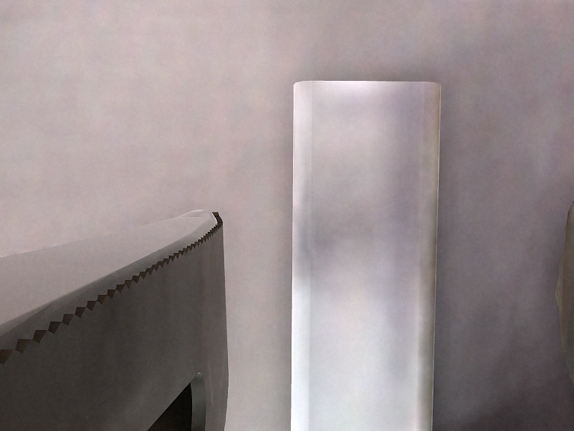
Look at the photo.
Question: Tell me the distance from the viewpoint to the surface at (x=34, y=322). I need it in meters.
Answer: 0.026 meters.

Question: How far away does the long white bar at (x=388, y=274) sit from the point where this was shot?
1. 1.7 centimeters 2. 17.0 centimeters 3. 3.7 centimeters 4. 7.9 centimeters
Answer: 4.

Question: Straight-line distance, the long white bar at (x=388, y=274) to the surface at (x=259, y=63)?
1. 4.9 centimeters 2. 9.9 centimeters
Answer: 1.

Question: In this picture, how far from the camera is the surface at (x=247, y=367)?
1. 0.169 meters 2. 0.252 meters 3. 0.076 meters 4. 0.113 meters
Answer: 4.

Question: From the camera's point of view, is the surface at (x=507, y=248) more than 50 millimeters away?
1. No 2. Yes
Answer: 2.

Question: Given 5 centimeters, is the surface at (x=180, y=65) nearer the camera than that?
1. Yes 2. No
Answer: 2.

